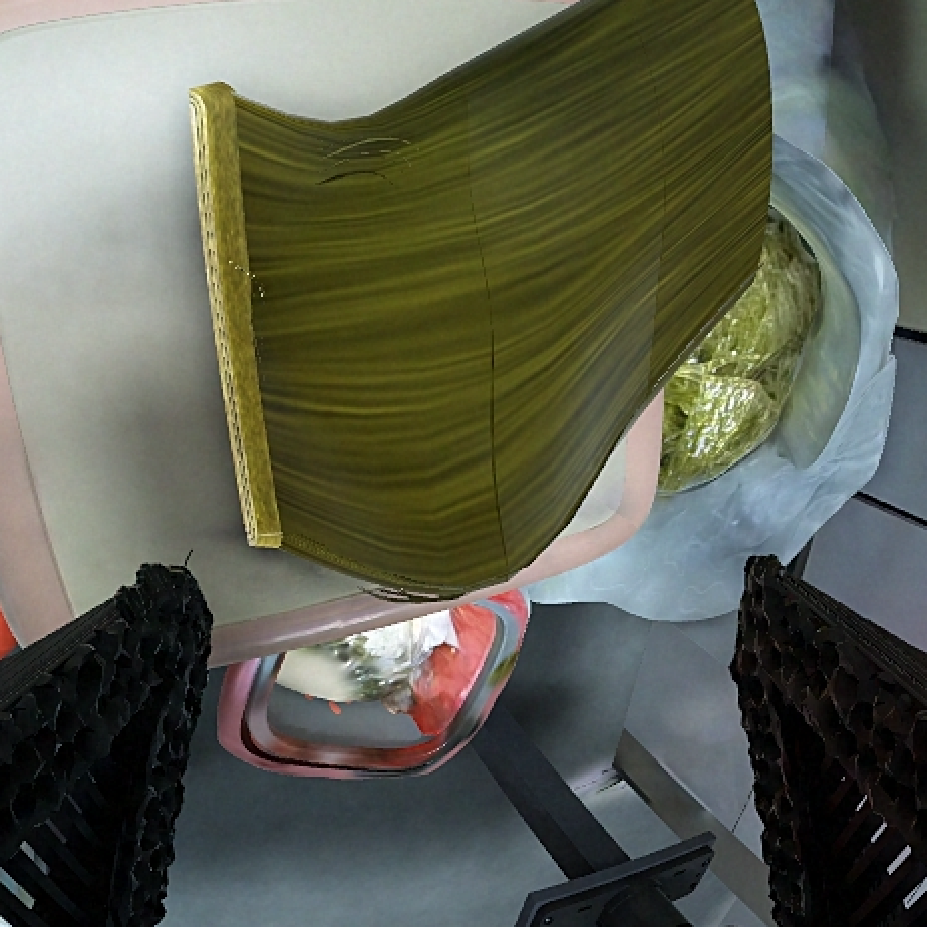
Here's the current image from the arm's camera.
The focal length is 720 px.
[request] With the gripper opened to 20 centimeters, will the curved olive green sheet at [376, 301] fit between the fingers?
[reply] Yes
[request] How distant is the waste bin at [348, 739] from the curved olive green sheet at [376, 301]? No need to be exact. Use a full sentence.
[reply] distance from the curved olive green sheet at [376, 301] to the waste bin at [348, 739] is roughly 53 centimeters
[request] How far away from the viewer does the waste bin at [348, 739] sit? No need to be exact. Use a full sentence.
[reply] The depth at the waste bin at [348, 739] is 57 centimeters.
